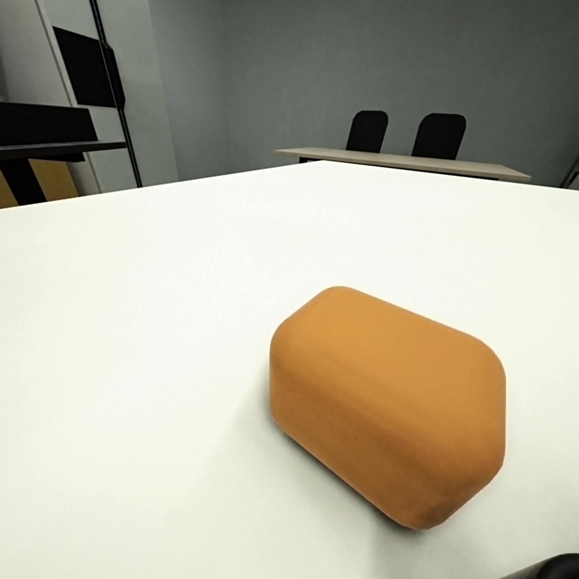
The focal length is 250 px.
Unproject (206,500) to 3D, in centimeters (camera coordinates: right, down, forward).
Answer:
(-2.4, 6.1, 7.3)

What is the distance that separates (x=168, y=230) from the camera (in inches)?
9.81

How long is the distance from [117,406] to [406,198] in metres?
0.48

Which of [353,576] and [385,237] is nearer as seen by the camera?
[353,576]

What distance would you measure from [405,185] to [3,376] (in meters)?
0.65

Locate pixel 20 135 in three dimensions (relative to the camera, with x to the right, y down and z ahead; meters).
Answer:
(-0.682, -0.392, 0.634)

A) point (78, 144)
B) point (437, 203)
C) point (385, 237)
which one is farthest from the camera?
point (78, 144)

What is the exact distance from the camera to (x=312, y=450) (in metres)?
0.07

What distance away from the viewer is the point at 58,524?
0.07 metres

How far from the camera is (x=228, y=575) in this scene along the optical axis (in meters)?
0.06

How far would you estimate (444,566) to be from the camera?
0.211ft

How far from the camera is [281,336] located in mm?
69

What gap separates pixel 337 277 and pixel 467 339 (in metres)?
0.12

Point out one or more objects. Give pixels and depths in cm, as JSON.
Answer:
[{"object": "toy loaf", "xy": [420, 394], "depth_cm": 5.2}]

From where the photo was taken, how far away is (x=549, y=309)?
0.17m

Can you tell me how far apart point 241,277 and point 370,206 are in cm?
28.0

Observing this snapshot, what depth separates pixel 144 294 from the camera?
156 millimetres

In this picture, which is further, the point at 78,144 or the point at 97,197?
the point at 78,144
